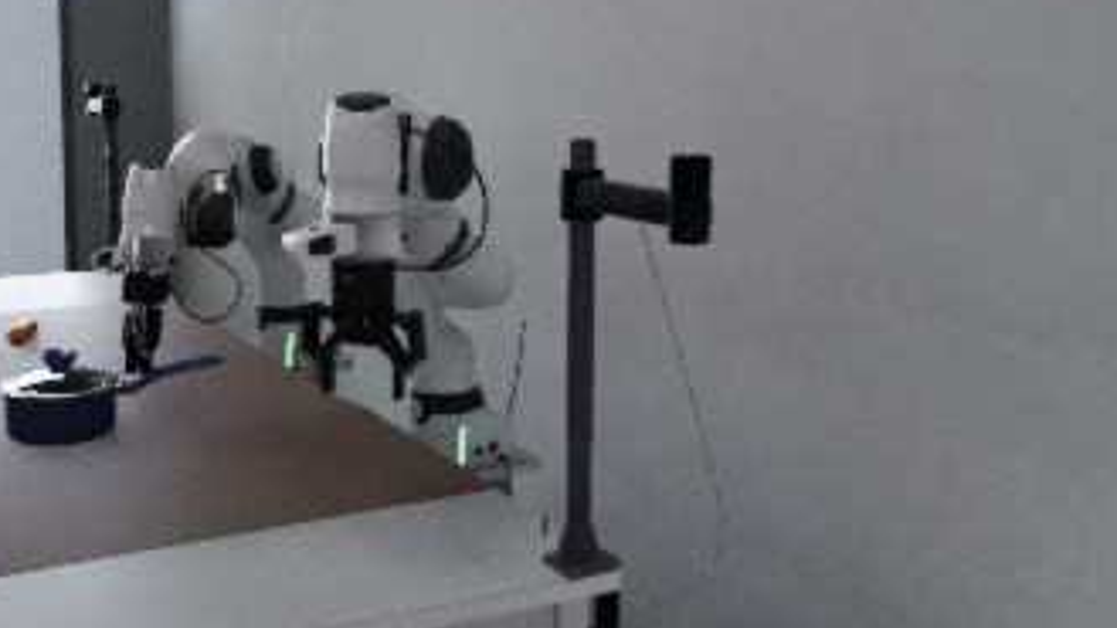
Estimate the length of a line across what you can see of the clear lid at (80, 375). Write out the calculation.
Physical span ≈ 13.8 cm
Edge pixels: (23, 375), (115, 375)
Span in the image = 115 - 23 = 92 px
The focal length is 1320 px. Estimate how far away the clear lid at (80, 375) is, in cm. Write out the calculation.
Distance = focal length × physical span / span in the image = 1320 × 13.8 / 92 = 198.0 cm
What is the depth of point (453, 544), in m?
1.62
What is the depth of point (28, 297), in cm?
320.9
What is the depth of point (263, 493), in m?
1.80
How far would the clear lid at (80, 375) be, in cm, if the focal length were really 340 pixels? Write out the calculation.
Distance = focal length × physical span / span in the image = 340 × 13.8 / 92 = 51.0 cm
